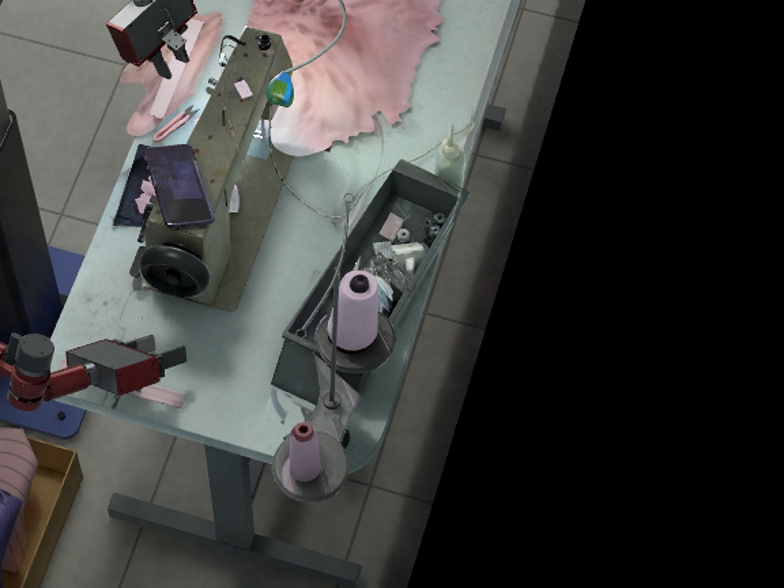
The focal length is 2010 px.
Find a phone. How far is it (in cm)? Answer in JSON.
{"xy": [180, 159], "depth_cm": 330.6}
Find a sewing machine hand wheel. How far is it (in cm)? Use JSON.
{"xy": [187, 268], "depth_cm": 324.3}
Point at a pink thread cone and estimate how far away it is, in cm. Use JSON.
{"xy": [304, 463], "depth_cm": 314.5}
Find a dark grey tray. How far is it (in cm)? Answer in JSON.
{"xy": [423, 191], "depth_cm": 353.1}
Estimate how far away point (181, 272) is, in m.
3.282
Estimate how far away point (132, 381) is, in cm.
325.3
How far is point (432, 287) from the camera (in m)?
4.358
